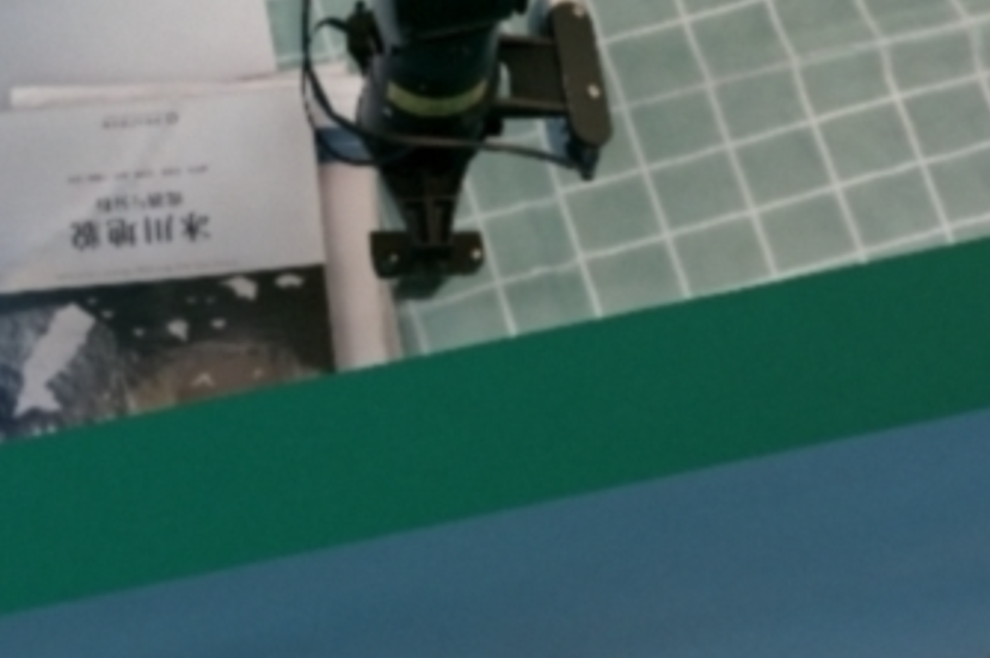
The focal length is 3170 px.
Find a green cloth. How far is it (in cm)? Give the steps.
Location: (200, 517)
Endpoints: (129, 415), (163, 580)
Apparent span = √((163 − 129)² + (580 − 415)²) = 168 px
Real span ≈ 5.6 cm
Depth = focal length × real span ÷ apparent span = 3170 × 5.6 ÷ 168 = 105.7 cm
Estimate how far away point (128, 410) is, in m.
1.62
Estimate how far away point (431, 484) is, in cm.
101.6
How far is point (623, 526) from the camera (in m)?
1.16
